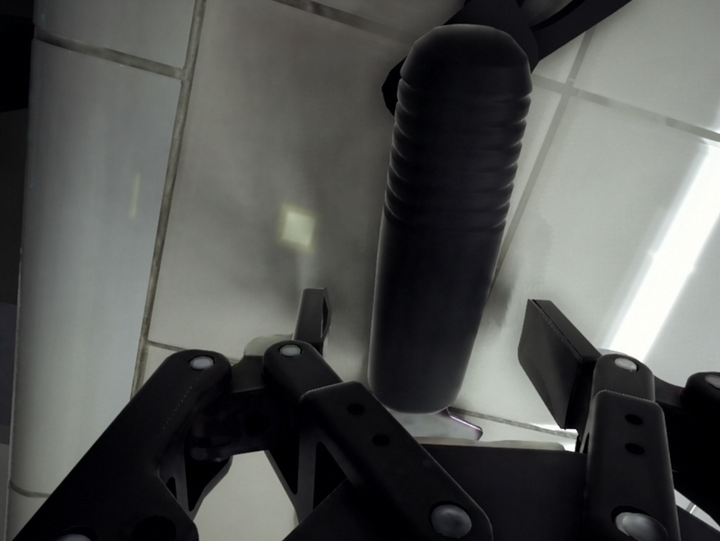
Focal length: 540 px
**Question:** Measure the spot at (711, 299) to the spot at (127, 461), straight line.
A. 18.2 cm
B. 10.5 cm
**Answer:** A

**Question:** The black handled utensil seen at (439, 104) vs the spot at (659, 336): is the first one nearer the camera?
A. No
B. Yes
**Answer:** B

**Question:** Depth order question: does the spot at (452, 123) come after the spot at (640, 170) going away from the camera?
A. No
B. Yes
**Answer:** A

